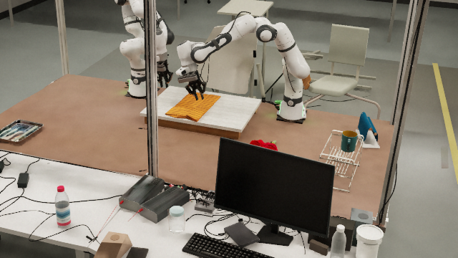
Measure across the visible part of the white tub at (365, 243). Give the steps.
Physical size ≈ 9.9 cm
Edges: (357, 240), (381, 241)
Size in pixels = √((381 − 357)² + (241 − 240)²) = 24 px
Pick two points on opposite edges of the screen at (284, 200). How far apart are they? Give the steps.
Physical size ≈ 50.9 cm
Edges: (215, 183), (330, 212)
Size in pixels = √((330 − 215)² + (212 − 183)²) = 119 px
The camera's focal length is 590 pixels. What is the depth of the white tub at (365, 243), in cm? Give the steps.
Depth = focal length × physical size / size in pixels = 590 × 9.9 / 24 = 243.4 cm
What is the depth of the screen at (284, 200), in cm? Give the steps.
Depth = focal length × physical size / size in pixels = 590 × 50.9 / 119 = 252.4 cm
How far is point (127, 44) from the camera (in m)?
3.790
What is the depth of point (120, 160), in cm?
320.2
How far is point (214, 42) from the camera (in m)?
3.355
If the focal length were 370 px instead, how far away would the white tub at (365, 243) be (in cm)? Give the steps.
Depth = focal length × physical size / size in pixels = 370 × 9.9 / 24 = 152.6 cm
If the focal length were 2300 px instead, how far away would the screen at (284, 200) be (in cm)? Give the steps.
Depth = focal length × physical size / size in pixels = 2300 × 50.9 / 119 = 983.8 cm
